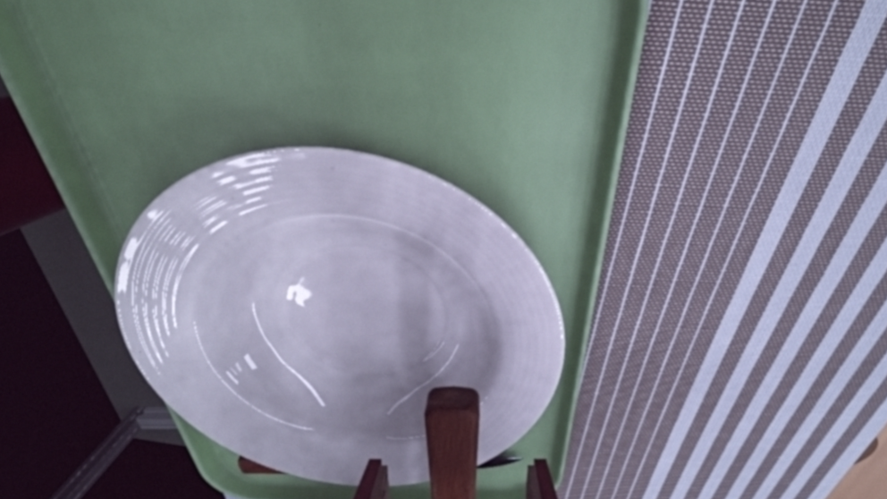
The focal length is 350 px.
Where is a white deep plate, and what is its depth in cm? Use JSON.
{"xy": [312, 250], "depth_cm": 18.4}
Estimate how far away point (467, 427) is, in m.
0.104
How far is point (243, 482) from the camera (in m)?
0.276
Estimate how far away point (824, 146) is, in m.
0.172
